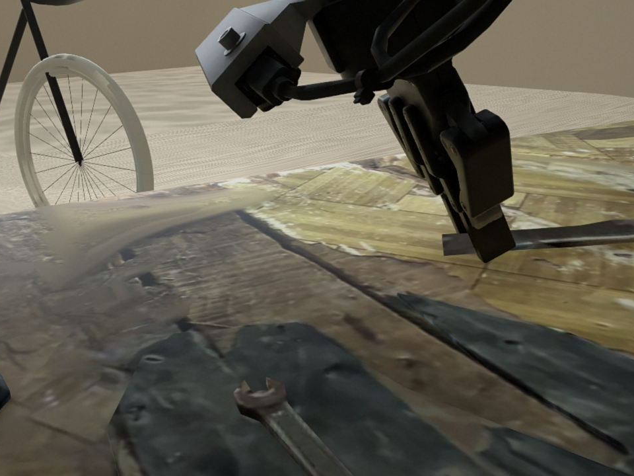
Please tell me whether the long spanner at (x=603, y=230) or the small dark spanner at (x=281, y=413) is farther from the camera.
1: the long spanner 2: the small dark spanner
Answer: 1
Is it the case that point (x=448, y=332) lies farther from the camera than point (x=400, y=437)?
1: No 2: Yes
Answer: 2
I'm trying to tell which is farther from the camera, point (x=424, y=171) or point (x=397, y=427).
1: point (x=397, y=427) 2: point (x=424, y=171)
Answer: 2
Tell me the distance from the camera to point (x=359, y=32).
1: 0.562 m 2: 0.960 m 3: 0.193 m 4: 0.329 m
Answer: 4
Tell me the distance from the camera to point (x=468, y=444).
1: 0.121 m 2: 0.062 m 3: 0.237 m
Answer: 3
Distance from the long spanner at (x=603, y=230) to point (x=359, y=32)?
1: 0.214 m 2: 0.470 m 3: 1.034 m
Answer: 1
How far off is the small dark spanner at (x=281, y=413) from point (x=468, y=444)?
1: 0.033 m 2: 0.068 m
Answer: 2
Estimate depth: point (x=333, y=24).
1: 0.335 m 2: 0.156 m
Answer: 1
